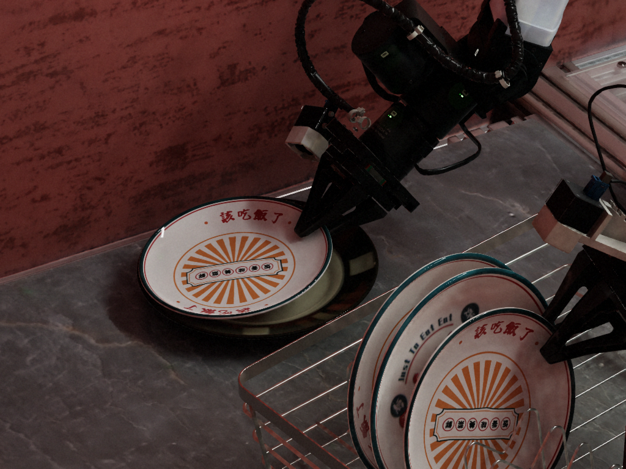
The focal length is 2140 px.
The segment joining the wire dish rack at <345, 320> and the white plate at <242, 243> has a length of 0.25m.
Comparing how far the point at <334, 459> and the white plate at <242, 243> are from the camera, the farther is the white plate at <242, 243>.
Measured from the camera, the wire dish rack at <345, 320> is 1.78m away.
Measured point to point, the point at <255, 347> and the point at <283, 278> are 0.07m apart.
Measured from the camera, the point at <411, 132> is 1.98m away.
